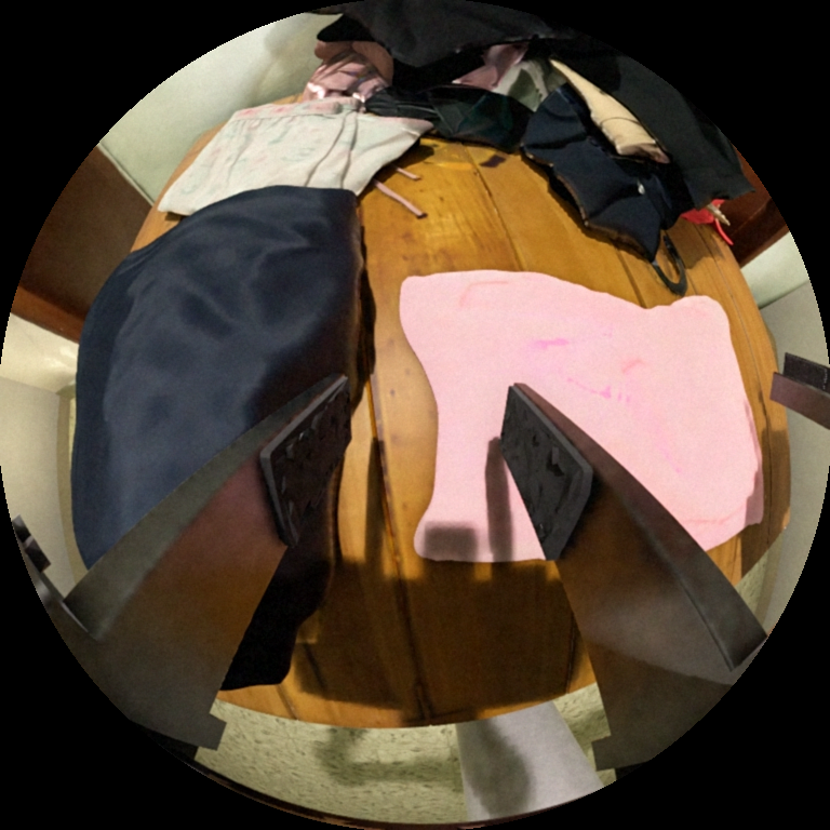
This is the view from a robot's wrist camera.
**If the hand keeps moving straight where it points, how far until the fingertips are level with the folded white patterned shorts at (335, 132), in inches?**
around 5.7 inches

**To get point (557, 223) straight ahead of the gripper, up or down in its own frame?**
up

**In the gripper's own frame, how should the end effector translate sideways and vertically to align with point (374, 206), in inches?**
left 1.6 inches, up 4.4 inches

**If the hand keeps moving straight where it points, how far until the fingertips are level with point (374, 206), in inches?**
around 4.9 inches

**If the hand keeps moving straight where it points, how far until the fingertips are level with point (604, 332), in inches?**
around 2.7 inches

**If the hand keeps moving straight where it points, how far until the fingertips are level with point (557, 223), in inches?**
around 5.0 inches

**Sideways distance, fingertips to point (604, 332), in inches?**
right 4.2 inches

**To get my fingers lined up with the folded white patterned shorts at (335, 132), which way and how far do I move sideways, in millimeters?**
left 80 millimeters

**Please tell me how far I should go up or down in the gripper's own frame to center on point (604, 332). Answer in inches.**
up 1.1 inches

